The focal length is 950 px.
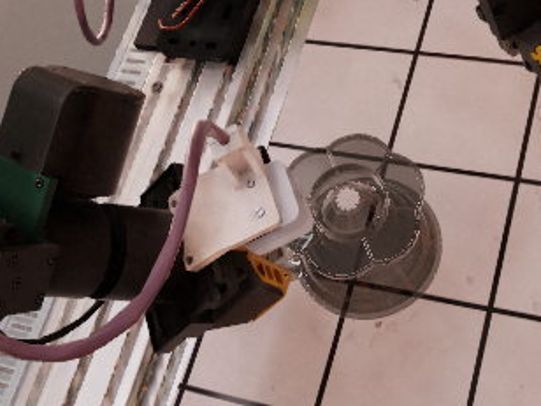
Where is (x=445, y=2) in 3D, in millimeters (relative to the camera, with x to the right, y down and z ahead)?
(145, -165, 767)

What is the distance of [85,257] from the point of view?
0.527 meters

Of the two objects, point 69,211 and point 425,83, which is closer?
point 69,211

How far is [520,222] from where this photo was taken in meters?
0.668

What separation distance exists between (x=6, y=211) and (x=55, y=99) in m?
0.065

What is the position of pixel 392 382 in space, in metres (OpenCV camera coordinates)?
(0.083, 0.120, 0.647)

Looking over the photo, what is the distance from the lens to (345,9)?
0.794m

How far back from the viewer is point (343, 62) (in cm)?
77.1

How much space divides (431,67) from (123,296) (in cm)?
32.4

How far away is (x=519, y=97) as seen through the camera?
71.0 cm

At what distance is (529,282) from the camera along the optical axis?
64.8 cm

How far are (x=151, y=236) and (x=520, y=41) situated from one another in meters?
0.245

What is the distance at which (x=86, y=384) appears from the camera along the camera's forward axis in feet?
2.346

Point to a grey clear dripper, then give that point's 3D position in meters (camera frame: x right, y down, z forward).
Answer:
[338,262], at (0.042, 0.037, 0.595)

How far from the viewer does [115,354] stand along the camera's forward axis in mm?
719

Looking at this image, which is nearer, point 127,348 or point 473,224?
point 473,224

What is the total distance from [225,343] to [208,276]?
5.50 inches
